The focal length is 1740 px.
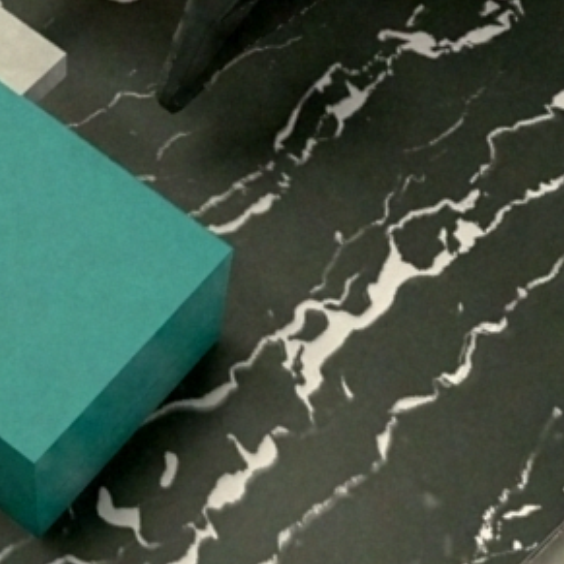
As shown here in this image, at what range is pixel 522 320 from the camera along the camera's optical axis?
0.58 m

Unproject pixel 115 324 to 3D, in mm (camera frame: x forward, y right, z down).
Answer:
(496, -47, 12)

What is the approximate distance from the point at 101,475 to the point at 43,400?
6.4 cm

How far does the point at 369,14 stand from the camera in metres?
0.63

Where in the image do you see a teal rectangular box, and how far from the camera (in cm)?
(14, 225), 50.7 cm

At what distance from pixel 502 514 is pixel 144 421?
0.379ft

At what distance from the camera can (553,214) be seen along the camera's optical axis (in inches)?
23.63

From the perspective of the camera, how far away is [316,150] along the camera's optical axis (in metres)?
0.60

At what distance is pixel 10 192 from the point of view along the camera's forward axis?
20.17 inches

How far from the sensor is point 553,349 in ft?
1.89

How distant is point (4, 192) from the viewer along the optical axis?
512 mm

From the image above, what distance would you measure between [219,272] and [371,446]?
3.22 inches

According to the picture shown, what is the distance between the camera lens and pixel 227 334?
1.859 ft

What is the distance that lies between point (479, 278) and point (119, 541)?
0.490 feet

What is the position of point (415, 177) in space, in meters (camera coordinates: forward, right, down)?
(0.601, 0.046, -0.036)
